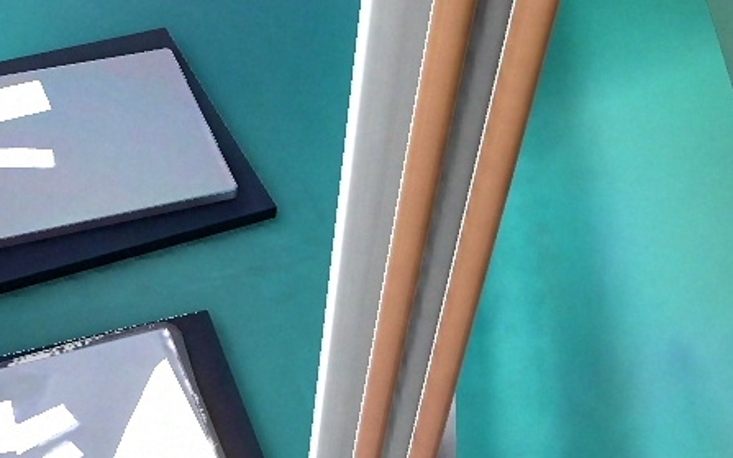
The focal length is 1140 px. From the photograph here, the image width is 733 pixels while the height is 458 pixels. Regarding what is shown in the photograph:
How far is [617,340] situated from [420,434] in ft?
2.578

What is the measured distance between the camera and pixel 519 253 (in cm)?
111.0

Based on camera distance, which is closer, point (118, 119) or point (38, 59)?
point (118, 119)

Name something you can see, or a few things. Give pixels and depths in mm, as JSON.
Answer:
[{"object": "upright pole", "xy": [415, 58], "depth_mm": 216}]

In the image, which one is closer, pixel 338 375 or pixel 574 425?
pixel 338 375

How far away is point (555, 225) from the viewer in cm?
114.2

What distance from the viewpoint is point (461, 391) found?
38.73 inches

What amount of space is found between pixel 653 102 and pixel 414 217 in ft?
3.673

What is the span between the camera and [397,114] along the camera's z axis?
0.741ft

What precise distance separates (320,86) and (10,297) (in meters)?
0.431

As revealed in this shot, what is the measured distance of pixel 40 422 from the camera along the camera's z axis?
2.862 feet

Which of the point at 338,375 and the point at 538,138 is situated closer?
the point at 338,375

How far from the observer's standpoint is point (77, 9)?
51.81 inches

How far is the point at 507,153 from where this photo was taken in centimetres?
22.1

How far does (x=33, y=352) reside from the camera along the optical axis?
37.16 inches

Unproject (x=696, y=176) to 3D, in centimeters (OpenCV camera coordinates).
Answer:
(34.8, -5.5, 121.8)

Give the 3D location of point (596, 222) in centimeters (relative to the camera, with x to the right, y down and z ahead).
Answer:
(23.0, -0.6, 115.2)

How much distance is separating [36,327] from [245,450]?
228 mm
